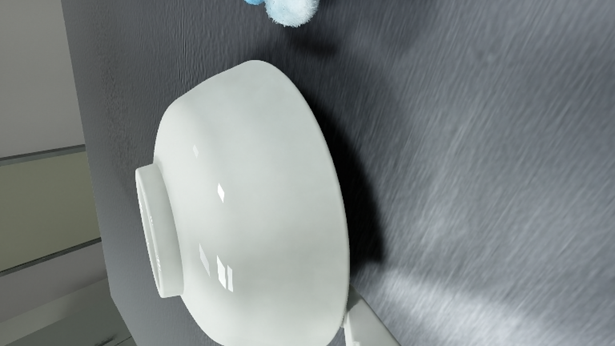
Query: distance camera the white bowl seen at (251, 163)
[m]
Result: Depth: 0.100 metres.
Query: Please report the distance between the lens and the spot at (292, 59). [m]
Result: 0.145 metres, roughly.
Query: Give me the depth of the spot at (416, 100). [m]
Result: Roughly 0.110 metres from the viewpoint.
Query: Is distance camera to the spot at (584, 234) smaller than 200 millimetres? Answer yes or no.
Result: Yes
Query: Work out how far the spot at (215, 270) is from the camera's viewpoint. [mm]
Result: Maybe 101 millimetres.
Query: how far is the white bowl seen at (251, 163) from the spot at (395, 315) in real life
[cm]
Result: It's about 9.5 centimetres.
